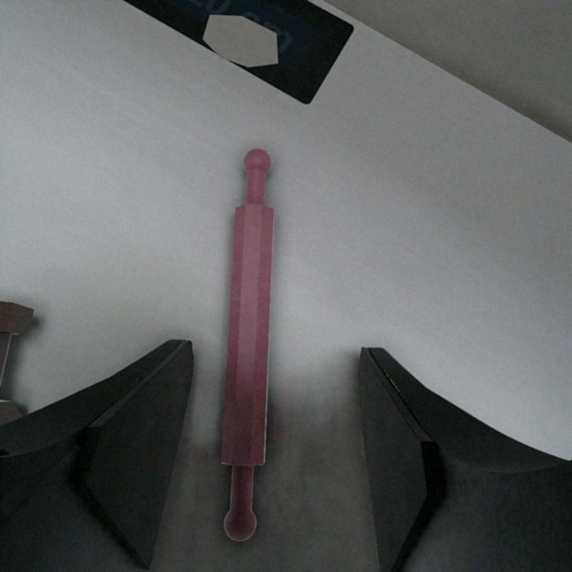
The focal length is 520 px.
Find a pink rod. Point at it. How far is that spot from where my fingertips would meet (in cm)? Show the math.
Where the fingertips would meet: at (271, 338), depth ≈ 14.4 cm
Pink rod: at (253, 360), depth ≈ 14.9 cm
Forward = object depth - fingertip depth = 14.9 - 14.4 = 0.5 cm
Right of the fingertips ≈ -0.5 cm
Down from the fingertips ≈ 0.7 cm
Total distance = sqrt(forward^2 + right^2 + down^2) = sqrt(0.5^2 + (-0.5)^2 + 0.7^2) = 1.0 cm
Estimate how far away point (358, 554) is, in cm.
14.9
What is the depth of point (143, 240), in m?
0.169
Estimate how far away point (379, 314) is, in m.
0.163
